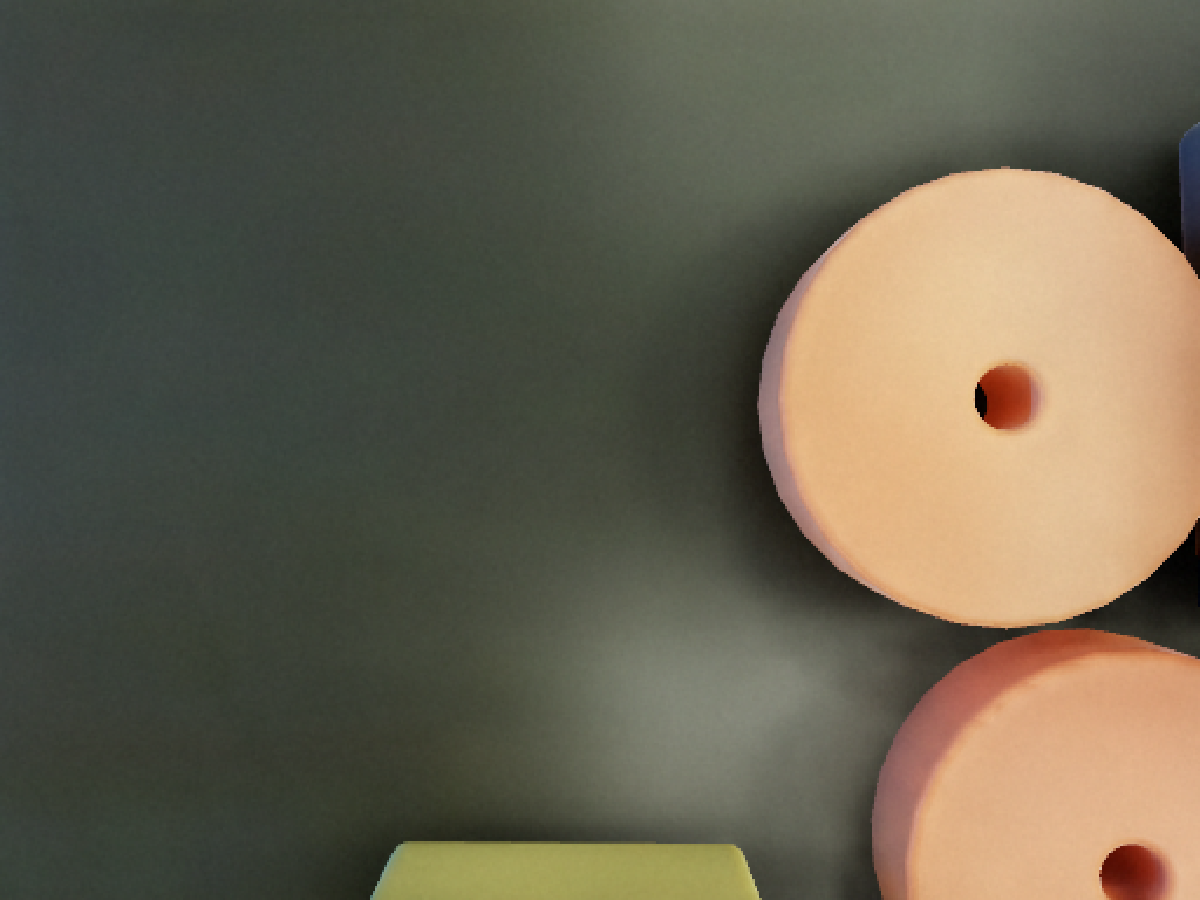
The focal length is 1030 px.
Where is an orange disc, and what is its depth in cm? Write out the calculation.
Position in the image: (1126, 453)
Edges: (978, 171), (978, 625)
Apparent size = 625 - 171 = 454 px
Real size: about 3.6 cm
Distance = focal length * real size / apparent size = 1030 * 3.6 / 454 = 8.2 cm
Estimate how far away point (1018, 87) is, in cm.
9.2
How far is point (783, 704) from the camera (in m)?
0.091
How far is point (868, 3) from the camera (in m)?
0.092
